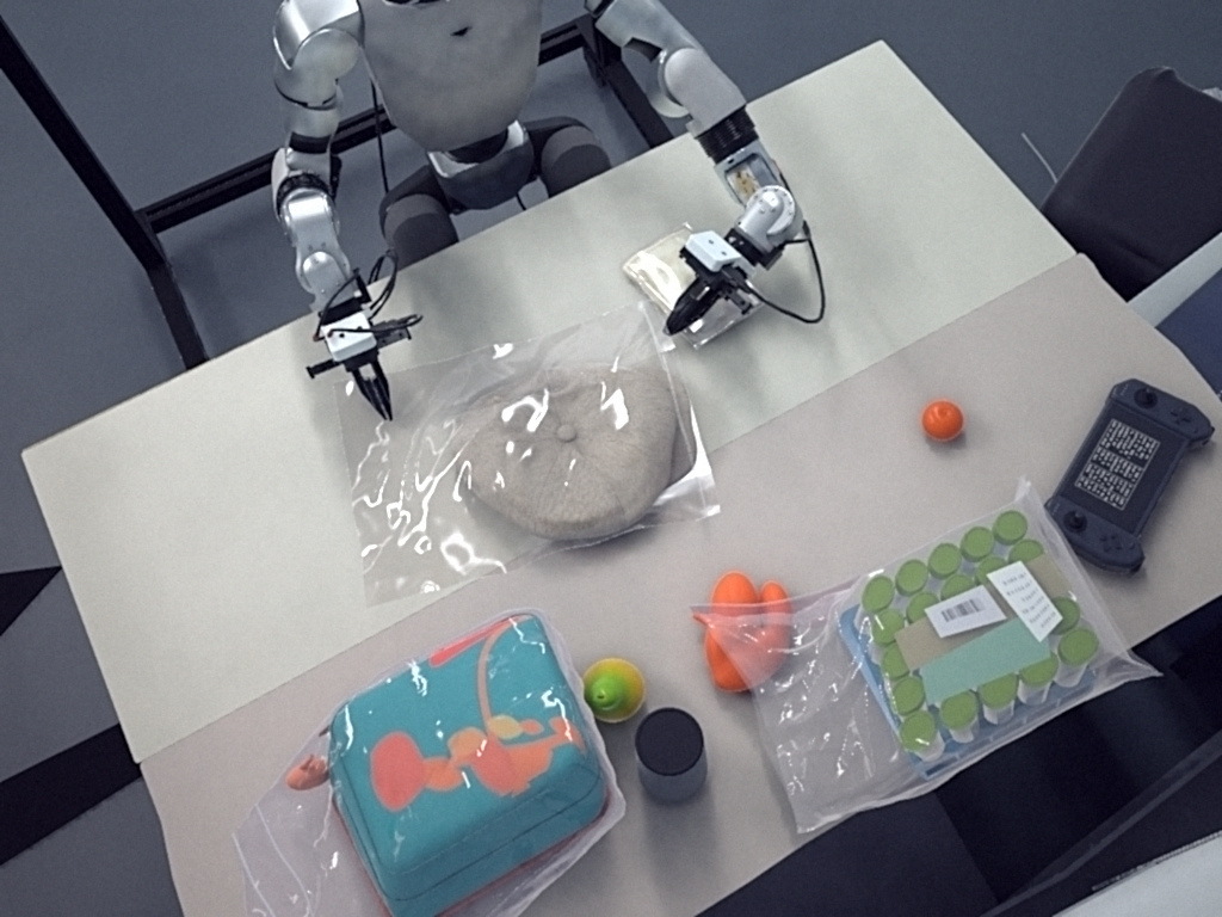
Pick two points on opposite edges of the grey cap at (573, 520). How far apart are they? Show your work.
Actual size ≈ 7.3 cm
Endpoints: (541, 524), (610, 516)
Size in pixels = √((610 − 541)² + (524 − 516)²) = 69 px
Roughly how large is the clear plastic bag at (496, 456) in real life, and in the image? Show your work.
Actual size ≈ 39.2 cm
Endpoints: (351, 495), (691, 406)
Size in pixels = √((691 − 351)² + (495 − 406)²) = 351 px
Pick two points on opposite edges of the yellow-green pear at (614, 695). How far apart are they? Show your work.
Actual size ≈ 6.2 cm
Endpoints: (612, 659), (616, 721)
Size in pixels = √((616 − 612)² + (721 − 659)²) = 62 px
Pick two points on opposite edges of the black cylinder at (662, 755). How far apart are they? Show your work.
Actual size ≈ 6.4 cm
Endpoints: (636, 759), (705, 750)
Size in pixels = √((705 − 636)² + (759 − 750)²) = 70 px
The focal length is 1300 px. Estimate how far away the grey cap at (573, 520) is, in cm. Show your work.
Depth = focal length × actual size / size in pixels = 1300 × 7.3 / 69 = 137.5 cm
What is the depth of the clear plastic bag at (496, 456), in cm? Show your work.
Depth = focal length × actual size / size in pixels = 1300 × 39.2 / 351 = 145.2 cm
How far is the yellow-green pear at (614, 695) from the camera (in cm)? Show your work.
Depth = focal length × actual size / size in pixels = 1300 × 6.2 / 62 = 130.0 cm
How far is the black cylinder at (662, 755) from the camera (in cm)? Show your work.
Depth = focal length × actual size / size in pixels = 1300 × 6.4 / 70 = 118.9 cm
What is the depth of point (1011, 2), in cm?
266.5
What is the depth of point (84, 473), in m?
1.49
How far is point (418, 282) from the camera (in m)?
1.56
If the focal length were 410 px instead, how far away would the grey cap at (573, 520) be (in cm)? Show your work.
Depth = focal length × actual size / size in pixels = 410 × 7.3 / 69 = 43.4 cm
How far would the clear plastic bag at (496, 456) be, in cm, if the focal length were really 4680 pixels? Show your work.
Depth = focal length × actual size / size in pixels = 4680 × 39.2 / 351 = 522.7 cm
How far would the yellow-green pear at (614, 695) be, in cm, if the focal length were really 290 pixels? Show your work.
Depth = focal length × actual size / size in pixels = 290 × 6.2 / 62 = 29.0 cm
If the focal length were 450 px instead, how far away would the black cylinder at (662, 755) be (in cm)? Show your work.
Depth = focal length × actual size / size in pixels = 450 × 6.4 / 70 = 41.1 cm
